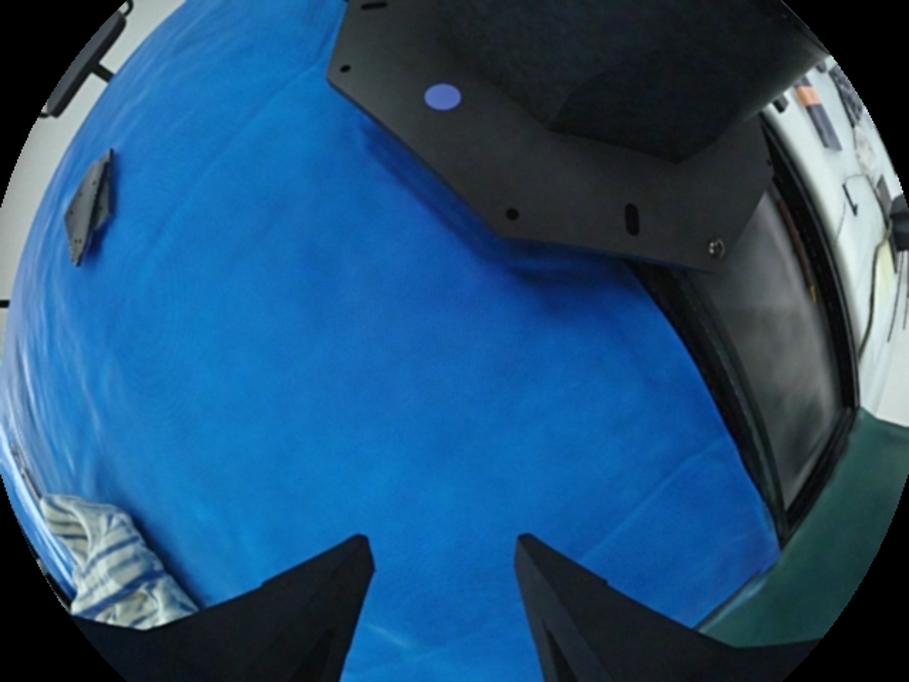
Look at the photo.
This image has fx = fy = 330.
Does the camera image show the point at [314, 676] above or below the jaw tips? below
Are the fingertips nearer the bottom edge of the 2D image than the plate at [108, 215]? yes
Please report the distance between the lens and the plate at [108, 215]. 4.4in
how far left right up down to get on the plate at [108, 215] 8.6in to the left and 5.4in up
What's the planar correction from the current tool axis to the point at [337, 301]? 1.8in to the left and 2.9in up
